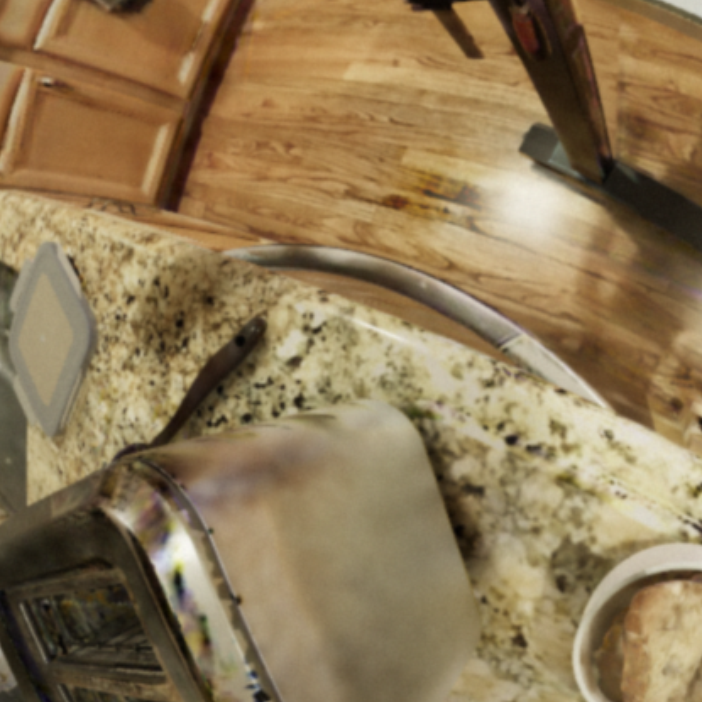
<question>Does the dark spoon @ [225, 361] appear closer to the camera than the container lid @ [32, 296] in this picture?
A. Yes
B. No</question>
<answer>A.</answer>
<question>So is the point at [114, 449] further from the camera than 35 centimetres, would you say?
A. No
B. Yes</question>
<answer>B.</answer>
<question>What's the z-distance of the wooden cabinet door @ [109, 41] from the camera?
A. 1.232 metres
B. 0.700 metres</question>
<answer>A.</answer>
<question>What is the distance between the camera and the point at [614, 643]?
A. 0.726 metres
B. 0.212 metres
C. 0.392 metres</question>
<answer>B.</answer>
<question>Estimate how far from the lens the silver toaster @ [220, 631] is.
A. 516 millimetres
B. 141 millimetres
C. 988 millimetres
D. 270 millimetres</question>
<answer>B.</answer>
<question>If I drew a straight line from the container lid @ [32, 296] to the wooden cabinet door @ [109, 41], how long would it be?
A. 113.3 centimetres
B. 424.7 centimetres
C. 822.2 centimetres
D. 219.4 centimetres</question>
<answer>A.</answer>
